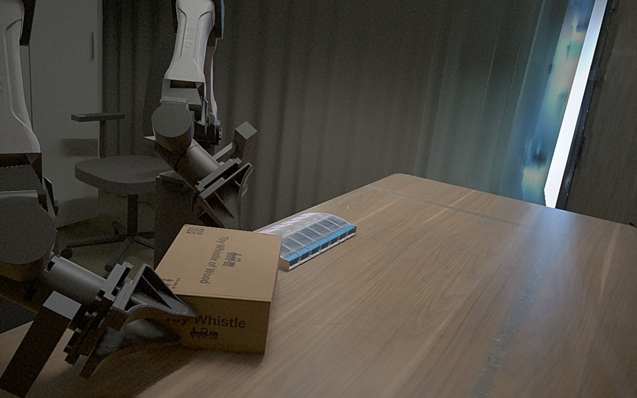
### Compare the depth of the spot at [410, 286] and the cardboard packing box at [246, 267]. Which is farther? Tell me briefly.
the spot at [410, 286]

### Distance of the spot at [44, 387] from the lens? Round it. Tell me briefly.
The depth is 56 cm.

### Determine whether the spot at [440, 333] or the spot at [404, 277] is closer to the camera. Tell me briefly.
The spot at [440, 333], I think.

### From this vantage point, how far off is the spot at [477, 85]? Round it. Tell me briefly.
Its depth is about 256 cm.

